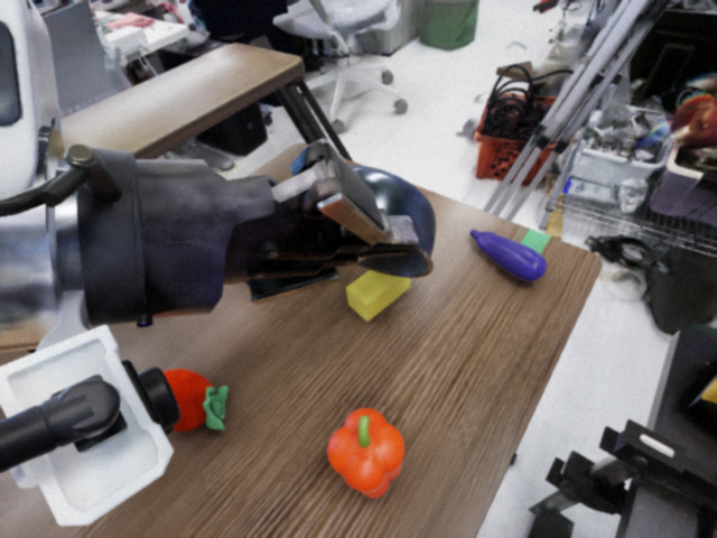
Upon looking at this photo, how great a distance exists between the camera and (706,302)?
1014 millimetres

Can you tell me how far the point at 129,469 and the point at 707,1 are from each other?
4.213 feet

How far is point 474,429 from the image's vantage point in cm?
29.7

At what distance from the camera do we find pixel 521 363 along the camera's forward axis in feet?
1.081

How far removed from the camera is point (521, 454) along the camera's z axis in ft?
3.010

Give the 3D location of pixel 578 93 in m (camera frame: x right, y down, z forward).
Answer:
(0.525, -0.418, 0.905)

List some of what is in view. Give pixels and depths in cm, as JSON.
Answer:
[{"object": "white chair", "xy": [344, 22], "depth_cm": 169.8}, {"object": "orange pepper", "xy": [378, 462], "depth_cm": 23.5}, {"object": "cable basket", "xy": [504, 136], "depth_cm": 143.3}, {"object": "yellow block", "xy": [370, 295], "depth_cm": 35.2}, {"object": "purple eggplant", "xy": [499, 250], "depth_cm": 38.6}]

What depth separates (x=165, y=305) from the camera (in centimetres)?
15.9

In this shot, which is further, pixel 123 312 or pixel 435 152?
pixel 435 152

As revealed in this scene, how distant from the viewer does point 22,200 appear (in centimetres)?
10.2

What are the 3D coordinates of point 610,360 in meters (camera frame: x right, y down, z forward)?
(0.698, 0.254, 1.053)

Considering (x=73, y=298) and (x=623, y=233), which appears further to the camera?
(x=623, y=233)

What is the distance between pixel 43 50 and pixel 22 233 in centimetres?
7.1

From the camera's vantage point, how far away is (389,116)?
6.675 feet

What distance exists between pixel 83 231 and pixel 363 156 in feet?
5.767

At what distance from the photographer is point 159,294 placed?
15.5 centimetres

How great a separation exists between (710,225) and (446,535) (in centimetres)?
138.1

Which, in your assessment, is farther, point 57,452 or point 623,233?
point 623,233
